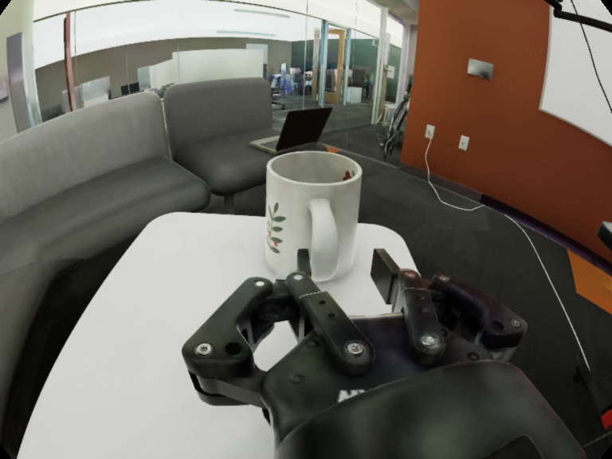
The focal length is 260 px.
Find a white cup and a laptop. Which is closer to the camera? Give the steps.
White cup: pixel (331, 194), depth ≈ 20.0 cm
Laptop: pixel (295, 135), depth ≈ 109.7 cm
Depths: 20.0 < 109.7
Answer: white cup
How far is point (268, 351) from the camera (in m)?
0.186
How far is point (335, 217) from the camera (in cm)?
21.3
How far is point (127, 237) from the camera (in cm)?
69.0
